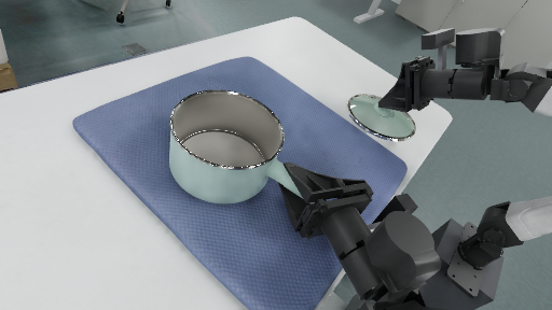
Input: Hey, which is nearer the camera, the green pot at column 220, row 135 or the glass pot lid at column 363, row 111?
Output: green pot
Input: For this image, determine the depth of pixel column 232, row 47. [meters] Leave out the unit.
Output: 0.838
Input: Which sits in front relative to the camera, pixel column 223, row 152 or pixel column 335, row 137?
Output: pixel column 223, row 152
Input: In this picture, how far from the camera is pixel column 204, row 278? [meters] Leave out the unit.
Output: 0.426
